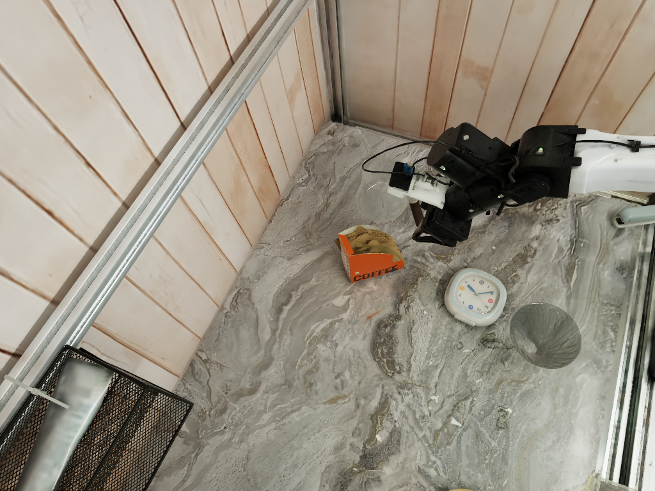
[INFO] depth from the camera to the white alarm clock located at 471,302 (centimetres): 82.3
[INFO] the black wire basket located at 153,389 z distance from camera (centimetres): 46.6
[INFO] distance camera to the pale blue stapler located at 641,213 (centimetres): 87.5
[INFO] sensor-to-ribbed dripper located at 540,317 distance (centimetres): 77.6
